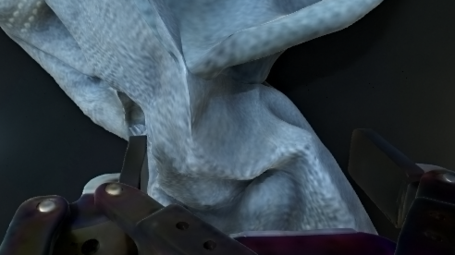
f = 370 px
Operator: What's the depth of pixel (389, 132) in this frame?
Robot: 8.0 in
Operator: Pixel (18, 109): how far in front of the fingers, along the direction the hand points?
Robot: 4.1 in
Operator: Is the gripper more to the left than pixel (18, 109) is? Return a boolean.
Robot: false
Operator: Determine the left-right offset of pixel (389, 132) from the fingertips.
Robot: right 3.5 in
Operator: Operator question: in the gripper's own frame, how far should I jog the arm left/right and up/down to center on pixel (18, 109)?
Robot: left 5.6 in and down 0.9 in
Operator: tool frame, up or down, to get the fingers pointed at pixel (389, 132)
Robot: down
